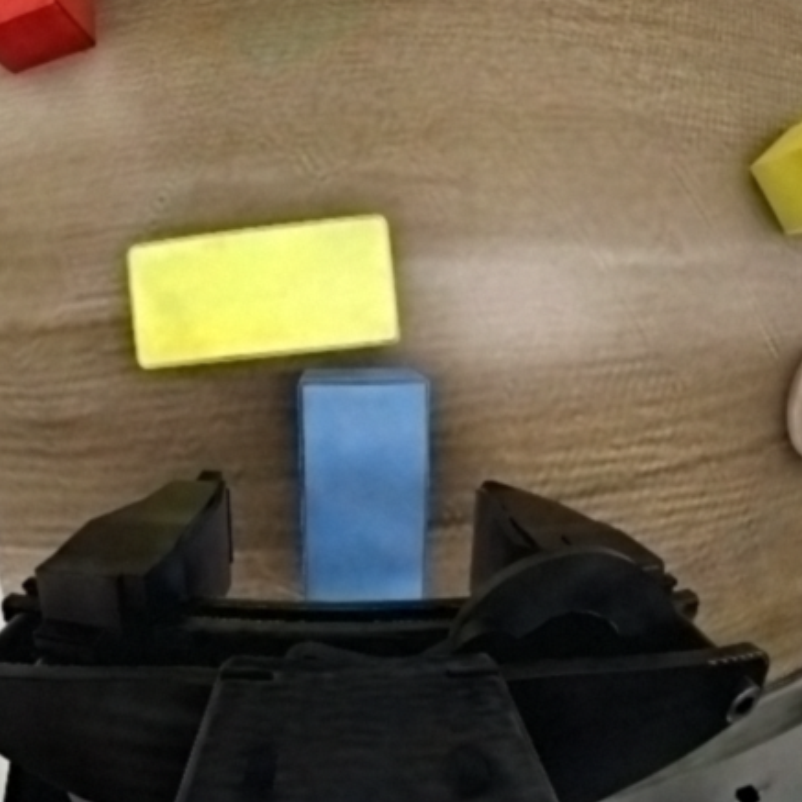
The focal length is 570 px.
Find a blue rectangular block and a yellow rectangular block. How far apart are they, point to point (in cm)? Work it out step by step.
Blue rectangular block: pixel (386, 445), depth ≈ 12.7 cm
Yellow rectangular block: pixel (296, 268), depth ≈ 12.7 cm
Offset in the image plane ≈ 4.4 cm
Depth offset = 12.7 - 12.7 = 0.0 cm
Total distance = √(offset in the image plane² + depth offset²) = √(4.4² + 0.0²) = 4.4 cm
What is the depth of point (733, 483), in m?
0.16
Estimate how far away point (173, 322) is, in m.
0.13
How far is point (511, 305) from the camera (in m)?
0.16
